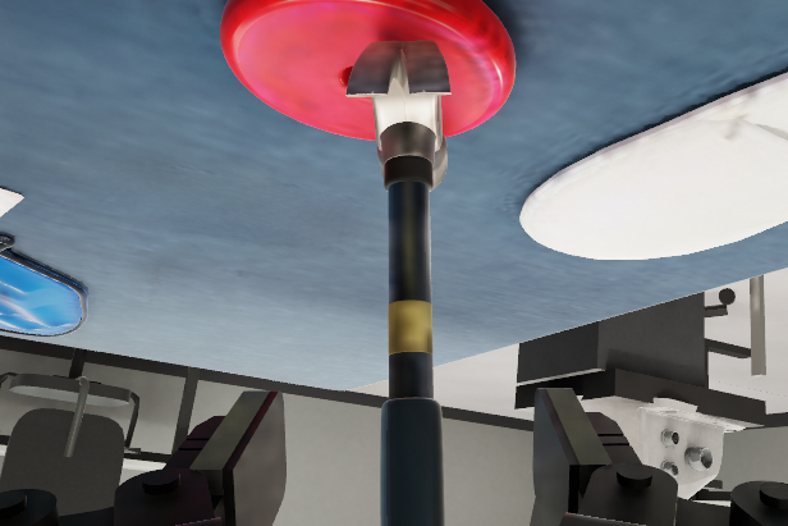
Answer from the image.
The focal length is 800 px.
From the jaws, how far left or right is the spot at (741, 18)? -> 9.7 centimeters to the right
From the jaws, how far left or right is the white shoe insole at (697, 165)? -> 10.6 centimeters to the right
From the jaws, how far left or right is the spot at (384, 33)? -> 0.9 centimeters to the left
